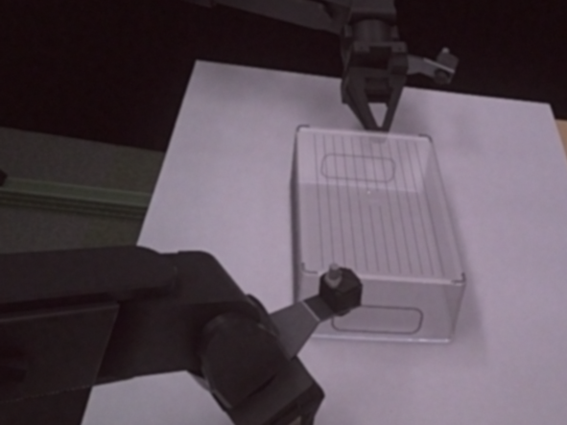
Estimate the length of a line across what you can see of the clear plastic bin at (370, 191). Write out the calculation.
Real size ≈ 16.7 cm
Edges: (289, 231), (456, 236)
Apparent size = sqrt((456 - 289)^2 + (236 - 231)^2) = 167 px
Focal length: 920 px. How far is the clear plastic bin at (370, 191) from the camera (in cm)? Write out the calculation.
Distance = focal length * real size / apparent size = 920 * 16.7 / 167 = 92.0 cm
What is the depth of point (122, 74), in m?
2.12
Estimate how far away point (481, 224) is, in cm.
104.9
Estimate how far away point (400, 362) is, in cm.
85.8
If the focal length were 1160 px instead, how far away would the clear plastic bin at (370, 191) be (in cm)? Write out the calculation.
Distance = focal length * real size / apparent size = 1160 * 16.7 / 167 = 116.0 cm
